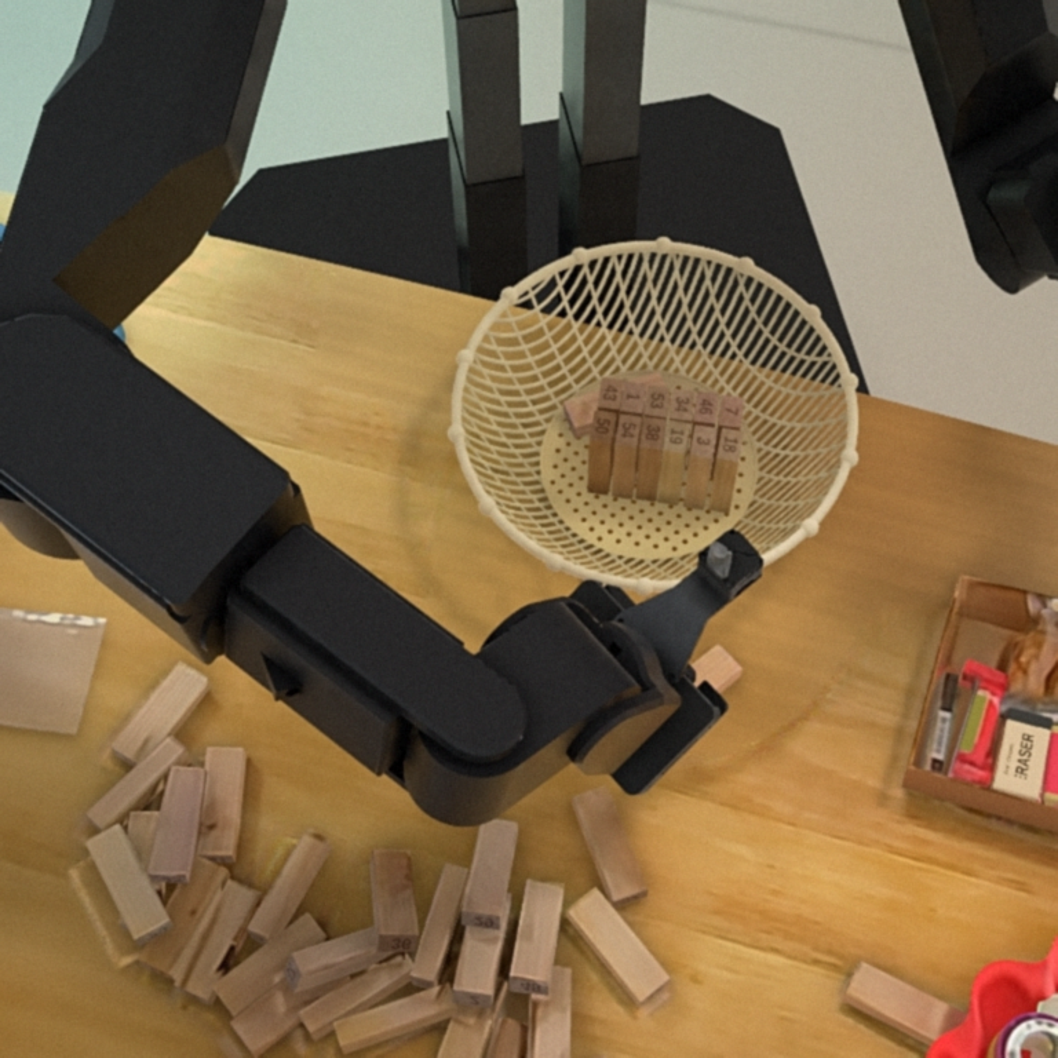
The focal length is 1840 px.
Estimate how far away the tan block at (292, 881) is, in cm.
100.1
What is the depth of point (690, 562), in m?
1.133
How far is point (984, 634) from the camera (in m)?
1.122
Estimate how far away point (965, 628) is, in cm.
112.4
